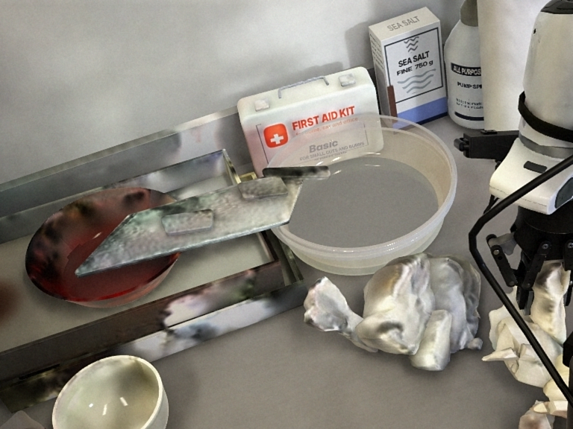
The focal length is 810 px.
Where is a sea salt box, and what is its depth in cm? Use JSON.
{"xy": [398, 53], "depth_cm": 116.8}
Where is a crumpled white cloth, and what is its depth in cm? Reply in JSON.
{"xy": [414, 302], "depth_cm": 93.5}
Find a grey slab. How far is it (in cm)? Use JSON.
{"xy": [257, 196], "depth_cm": 106.2}
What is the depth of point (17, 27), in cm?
106.5
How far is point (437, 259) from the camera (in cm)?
97.4
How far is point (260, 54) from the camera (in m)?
1.188
